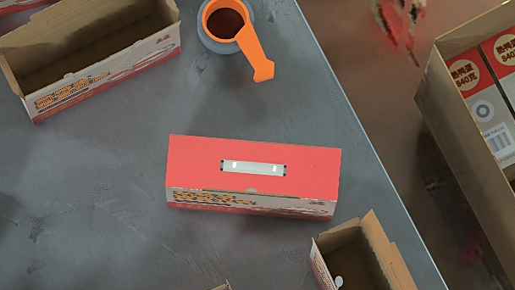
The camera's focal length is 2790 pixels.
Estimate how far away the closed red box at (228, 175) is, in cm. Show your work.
Actual size ≈ 27.8 cm
Edge pixels: (166, 170), (338, 185)
Size in pixels = √((338 − 166)² + (185 − 170)²) = 173 px
Depth = focal length × actual size ÷ size in pixels = 2790 × 27.8 ÷ 173 = 448.3 cm
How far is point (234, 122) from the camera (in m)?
4.714
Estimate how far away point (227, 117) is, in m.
4.715
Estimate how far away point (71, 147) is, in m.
4.712
